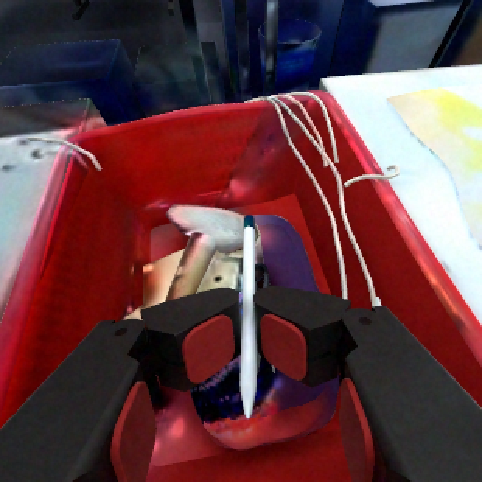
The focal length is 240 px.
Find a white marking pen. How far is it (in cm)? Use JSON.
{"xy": [249, 345], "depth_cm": 14.1}
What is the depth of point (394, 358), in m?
0.095
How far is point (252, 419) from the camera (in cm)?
20.7
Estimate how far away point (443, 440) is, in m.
0.068
